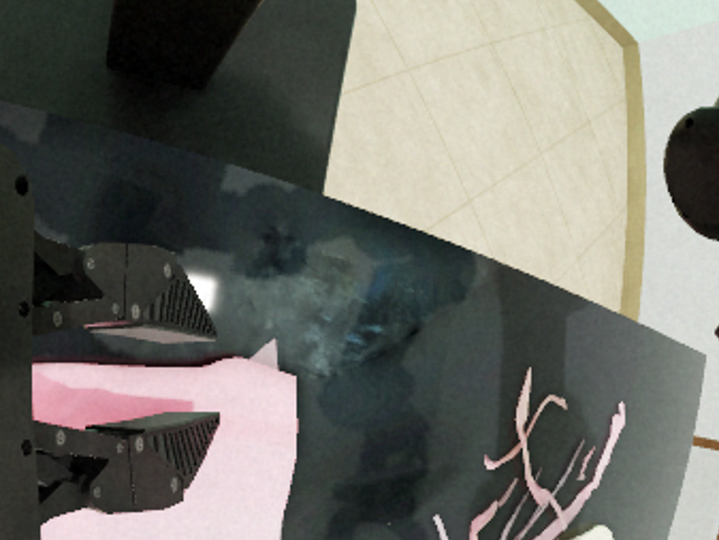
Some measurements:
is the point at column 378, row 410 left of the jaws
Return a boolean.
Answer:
false
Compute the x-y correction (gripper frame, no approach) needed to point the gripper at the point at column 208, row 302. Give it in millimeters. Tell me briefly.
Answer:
Shift 7 mm to the left and 39 mm up.
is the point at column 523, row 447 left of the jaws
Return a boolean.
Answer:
false
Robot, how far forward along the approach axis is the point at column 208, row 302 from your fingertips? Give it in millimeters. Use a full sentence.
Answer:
Ignoring sideways offset, the point at column 208, row 302 is ahead of the fingertips along the gripper's pointing direction by 35 mm.
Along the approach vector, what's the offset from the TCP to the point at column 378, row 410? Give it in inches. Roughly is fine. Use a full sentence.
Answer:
Counting only the direction the gripper points, the point at column 378, row 410 is ahead of the jaw tips by 4 in.
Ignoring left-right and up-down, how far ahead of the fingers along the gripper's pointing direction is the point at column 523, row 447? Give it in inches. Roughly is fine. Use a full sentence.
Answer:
The remaining forward travel before the fingers are even with the point at column 523, row 447 is 8 in.
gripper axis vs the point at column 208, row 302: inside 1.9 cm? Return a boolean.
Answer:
false
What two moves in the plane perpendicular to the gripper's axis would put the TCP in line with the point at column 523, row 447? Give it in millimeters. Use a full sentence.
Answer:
Move the gripper 198 mm to the right and 63 mm down.
